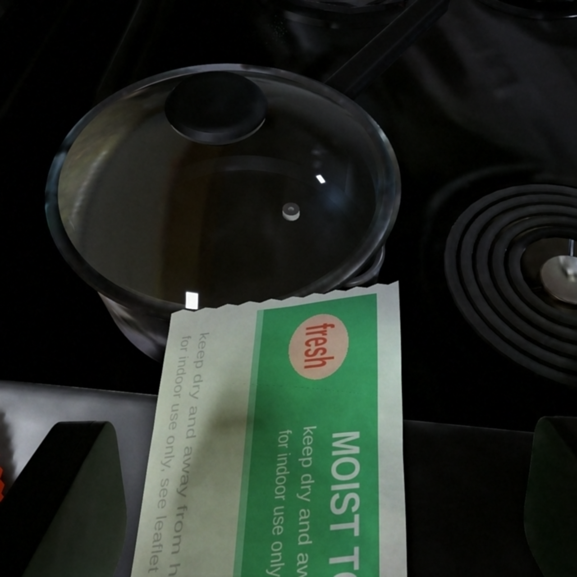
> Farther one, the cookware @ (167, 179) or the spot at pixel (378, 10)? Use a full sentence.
Comparing the cookware @ (167, 179) with the spot at pixel (378, 10), the object at greater depth is the spot at pixel (378, 10).
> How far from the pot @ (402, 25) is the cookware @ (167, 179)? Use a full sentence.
The distance separating the cookware @ (167, 179) and the pot @ (402, 25) is roughly 249 mm.
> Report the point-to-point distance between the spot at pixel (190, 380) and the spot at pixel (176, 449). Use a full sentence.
As the crow flies, the spot at pixel (190, 380) to the spot at pixel (176, 449) is 14 mm.
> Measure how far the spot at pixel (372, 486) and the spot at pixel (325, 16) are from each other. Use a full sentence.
The Euclidean distance from the spot at pixel (372, 486) to the spot at pixel (325, 16) measures 596 mm.
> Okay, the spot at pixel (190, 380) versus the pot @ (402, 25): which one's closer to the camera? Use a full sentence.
Of the spot at pixel (190, 380) and the pot @ (402, 25), nearest the camera position is the spot at pixel (190, 380).
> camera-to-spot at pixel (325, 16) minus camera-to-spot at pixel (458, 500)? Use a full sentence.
Relative to the camera, the spot at pixel (325, 16) is deeper than the spot at pixel (458, 500) by 500 mm.
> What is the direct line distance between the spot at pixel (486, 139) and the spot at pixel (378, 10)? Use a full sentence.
The segment joining the spot at pixel (486, 139) and the spot at pixel (378, 10) has a length of 205 mm.
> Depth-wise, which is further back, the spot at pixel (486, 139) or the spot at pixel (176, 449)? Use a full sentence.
Of the spot at pixel (486, 139) and the spot at pixel (176, 449), the more remote from the camera is the spot at pixel (486, 139).
